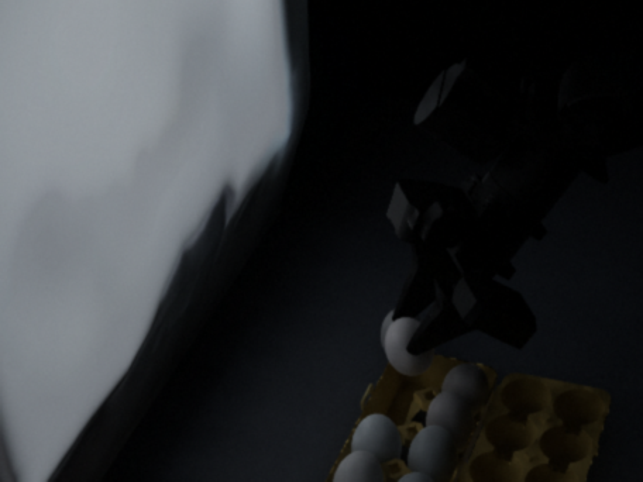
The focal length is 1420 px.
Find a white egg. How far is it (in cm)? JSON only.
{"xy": [403, 331], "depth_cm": 114.6}
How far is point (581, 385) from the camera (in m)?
1.164
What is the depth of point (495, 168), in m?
1.103
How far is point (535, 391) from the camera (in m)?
1.177
